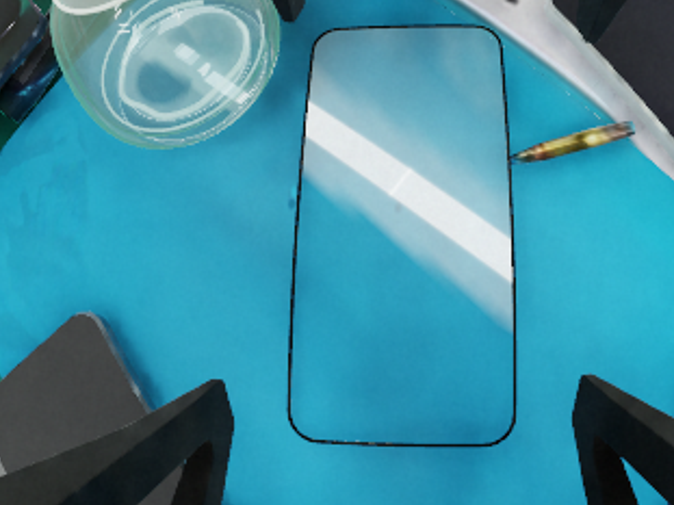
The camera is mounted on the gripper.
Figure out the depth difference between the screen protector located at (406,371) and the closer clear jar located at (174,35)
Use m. approx. 0.021 m
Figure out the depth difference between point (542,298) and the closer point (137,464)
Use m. approx. 0.082 m
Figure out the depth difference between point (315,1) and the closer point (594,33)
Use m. approx. 0.077 m
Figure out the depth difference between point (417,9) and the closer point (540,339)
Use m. approx. 0.032 m
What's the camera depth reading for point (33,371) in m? approx. 0.166 m
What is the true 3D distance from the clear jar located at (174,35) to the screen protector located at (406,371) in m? approx. 0.120 m
